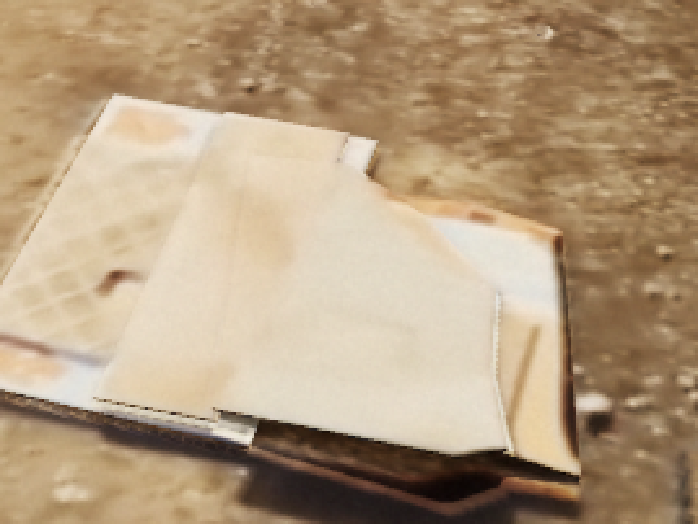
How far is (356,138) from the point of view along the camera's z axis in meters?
1.34

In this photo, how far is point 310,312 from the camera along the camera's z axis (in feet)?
3.95

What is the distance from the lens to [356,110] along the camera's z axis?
1372 millimetres

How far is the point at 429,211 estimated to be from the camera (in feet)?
4.23

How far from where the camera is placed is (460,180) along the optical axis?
131.9 cm

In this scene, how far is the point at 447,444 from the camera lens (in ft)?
3.68

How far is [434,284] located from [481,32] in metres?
0.31

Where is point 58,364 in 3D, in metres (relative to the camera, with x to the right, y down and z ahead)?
(-0.205, 0.073, 1.172)

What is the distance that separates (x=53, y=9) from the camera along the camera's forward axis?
1.45 meters

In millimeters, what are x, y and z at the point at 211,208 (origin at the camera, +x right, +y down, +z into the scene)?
(-105, -41, 1279)

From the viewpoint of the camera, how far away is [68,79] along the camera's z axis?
1388 mm

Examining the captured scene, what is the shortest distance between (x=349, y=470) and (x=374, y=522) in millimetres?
44

